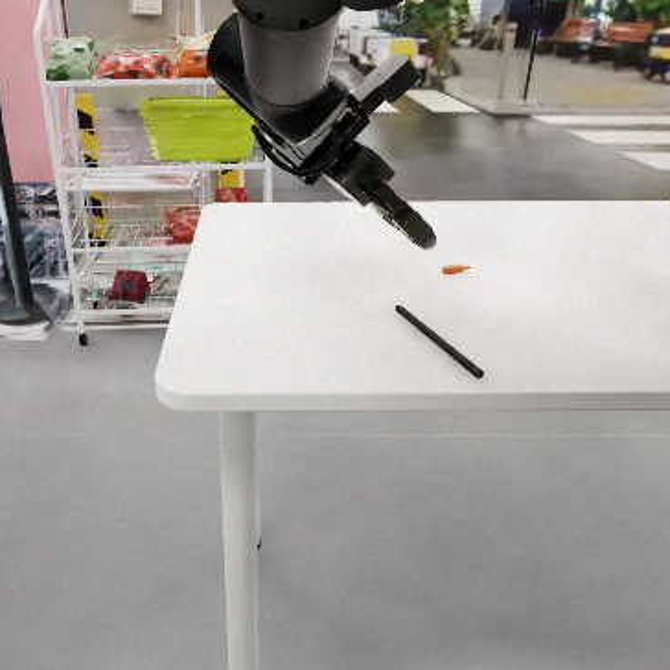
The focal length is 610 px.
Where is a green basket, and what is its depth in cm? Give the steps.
Pixel: (210, 142)
Opposite edges: (197, 95), (197, 161)
Apparent size = 161 - 95 = 66 px
True size ≈ 21.5 cm
Depth = focal length × true size / apparent size = 610 × 21.5 / 66 = 198.7 cm
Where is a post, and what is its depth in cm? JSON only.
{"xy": [21, 319], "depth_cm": 232.0}
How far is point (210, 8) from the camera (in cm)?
244.7
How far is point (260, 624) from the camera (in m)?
1.194
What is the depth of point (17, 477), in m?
1.572
